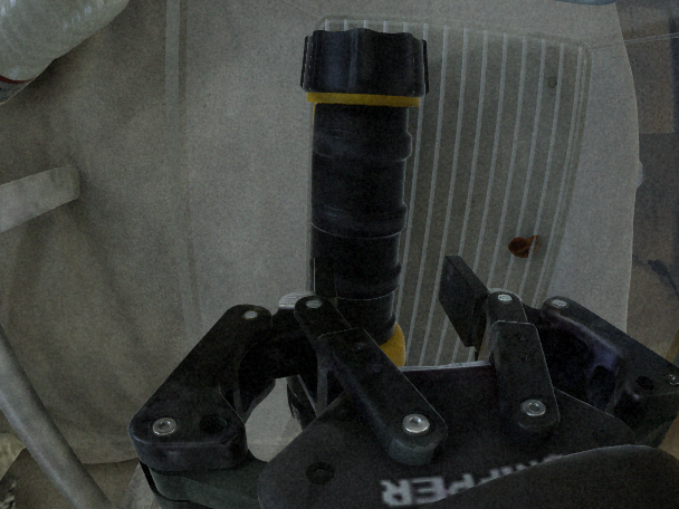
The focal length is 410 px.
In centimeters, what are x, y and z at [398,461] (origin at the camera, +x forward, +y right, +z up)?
(7.0, 1.1, -3.8)

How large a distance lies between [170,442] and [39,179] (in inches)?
9.40

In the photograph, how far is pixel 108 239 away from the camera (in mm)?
256

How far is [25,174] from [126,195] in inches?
4.58

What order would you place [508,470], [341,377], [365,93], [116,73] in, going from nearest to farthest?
[508,470]
[341,377]
[365,93]
[116,73]

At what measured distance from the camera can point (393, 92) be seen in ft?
0.478

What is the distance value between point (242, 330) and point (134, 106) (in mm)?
195

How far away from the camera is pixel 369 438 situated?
0.251 ft

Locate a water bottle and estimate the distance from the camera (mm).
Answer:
[64,0], 143 mm

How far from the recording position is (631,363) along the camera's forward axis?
0.090m

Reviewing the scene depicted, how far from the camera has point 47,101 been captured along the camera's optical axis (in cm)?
23.4

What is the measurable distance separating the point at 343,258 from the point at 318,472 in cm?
11.6

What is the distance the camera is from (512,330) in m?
0.101

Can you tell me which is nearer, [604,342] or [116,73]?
[604,342]

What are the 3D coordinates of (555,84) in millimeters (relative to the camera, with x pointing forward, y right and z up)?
(172, 107, 81)

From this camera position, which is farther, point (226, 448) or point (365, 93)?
point (365, 93)

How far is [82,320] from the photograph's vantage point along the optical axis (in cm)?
28.6

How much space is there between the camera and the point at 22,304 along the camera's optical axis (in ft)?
0.892
